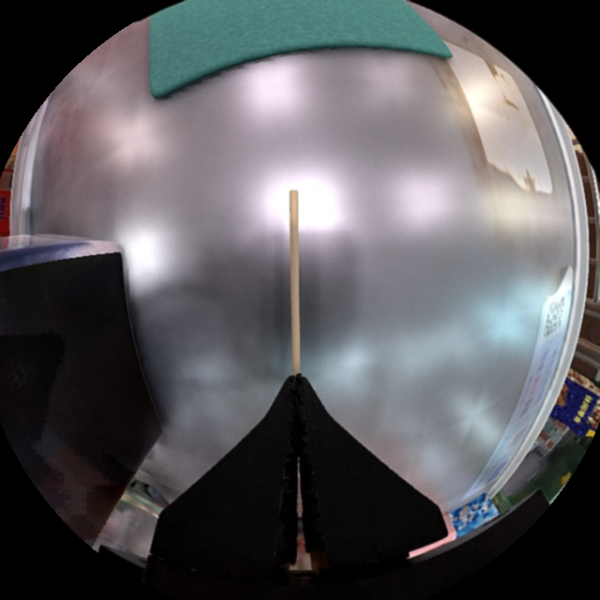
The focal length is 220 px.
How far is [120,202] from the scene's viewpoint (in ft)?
0.252

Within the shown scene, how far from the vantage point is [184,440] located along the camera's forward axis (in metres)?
0.110

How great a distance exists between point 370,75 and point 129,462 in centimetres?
23.0

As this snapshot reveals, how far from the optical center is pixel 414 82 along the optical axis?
6.6cm

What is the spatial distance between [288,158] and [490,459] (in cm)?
34.7

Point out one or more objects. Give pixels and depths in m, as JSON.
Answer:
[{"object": "thin wooden stick", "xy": [293, 214], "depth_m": 0.074}]

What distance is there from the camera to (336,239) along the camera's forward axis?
8.6 cm

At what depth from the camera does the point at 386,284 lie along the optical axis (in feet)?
0.300

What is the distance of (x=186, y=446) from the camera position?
0.112 m

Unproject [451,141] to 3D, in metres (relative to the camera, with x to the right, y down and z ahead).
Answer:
(0.078, -0.082, 0.075)

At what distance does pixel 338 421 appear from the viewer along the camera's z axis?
10.8 centimetres

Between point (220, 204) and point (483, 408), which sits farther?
point (483, 408)

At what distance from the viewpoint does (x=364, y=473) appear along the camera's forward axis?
0.032 meters

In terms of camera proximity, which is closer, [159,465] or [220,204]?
[220,204]

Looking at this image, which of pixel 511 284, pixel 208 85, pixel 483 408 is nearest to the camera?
pixel 208 85

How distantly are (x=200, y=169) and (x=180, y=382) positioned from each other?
103 millimetres

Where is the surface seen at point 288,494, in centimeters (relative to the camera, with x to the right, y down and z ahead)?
(-0.2, 3.4, 2.9)

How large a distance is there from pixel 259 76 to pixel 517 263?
0.177m
